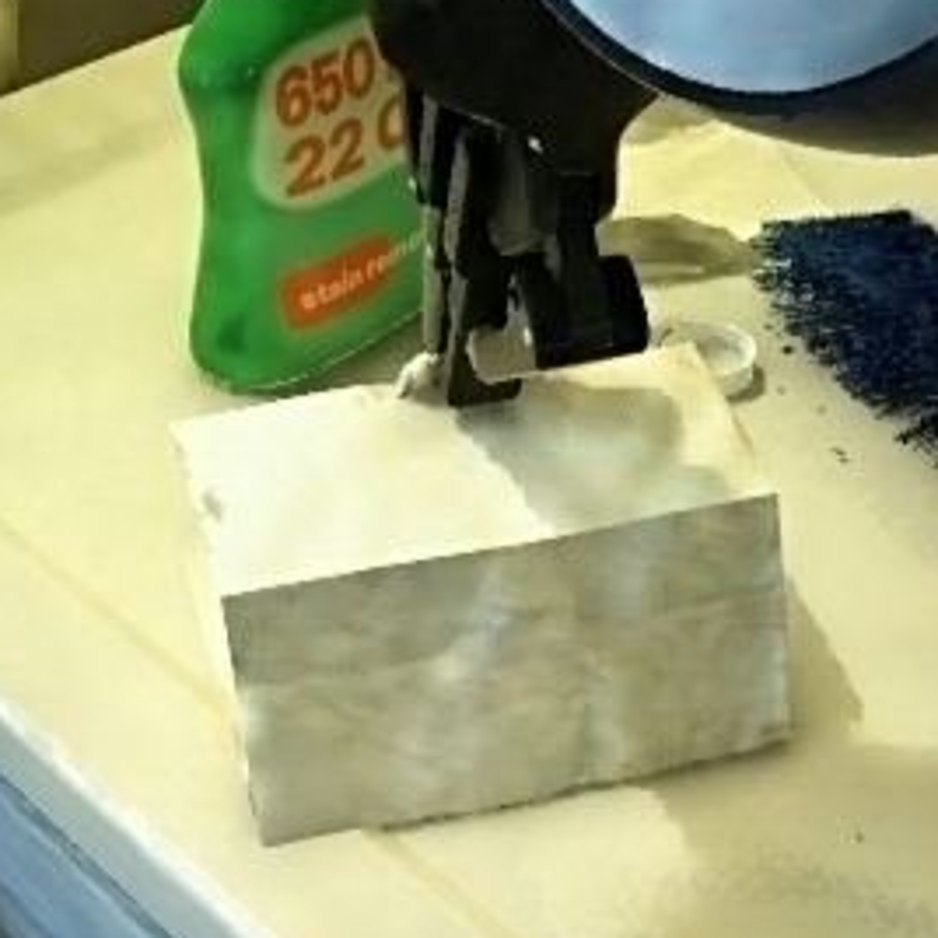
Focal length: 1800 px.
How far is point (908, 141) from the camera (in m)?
0.212
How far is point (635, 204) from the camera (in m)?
0.713
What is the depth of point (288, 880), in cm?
46.6
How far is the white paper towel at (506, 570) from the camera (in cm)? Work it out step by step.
True size ≈ 17.1 cm
Edge pixels: (207, 637), (780, 509)
Size in the image = √((780 − 207)² + (637 − 509)²) = 587 px
Distance from the camera = focal length × true size / size in the image = 1800 × 17.1 / 587 = 52.4 cm
